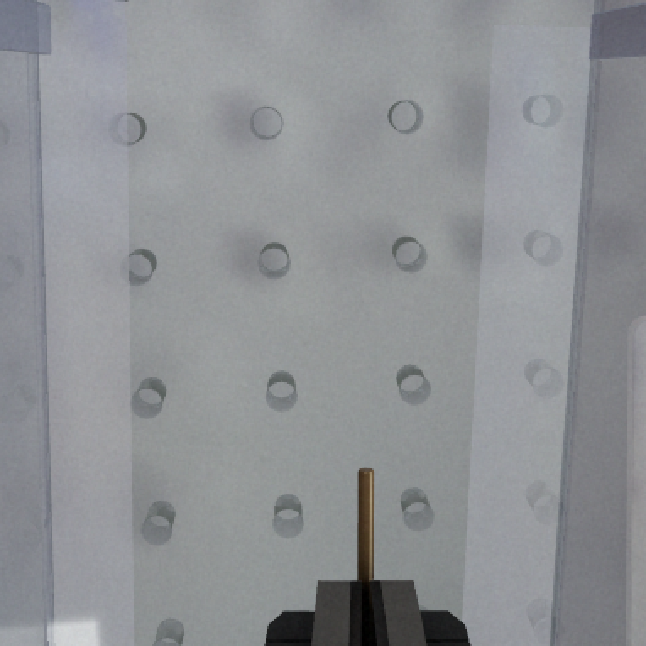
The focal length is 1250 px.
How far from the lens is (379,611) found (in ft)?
0.577

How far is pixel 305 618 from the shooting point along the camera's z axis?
184 mm

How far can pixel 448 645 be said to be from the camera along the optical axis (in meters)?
0.174

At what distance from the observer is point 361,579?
189 millimetres

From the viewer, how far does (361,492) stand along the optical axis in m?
0.187
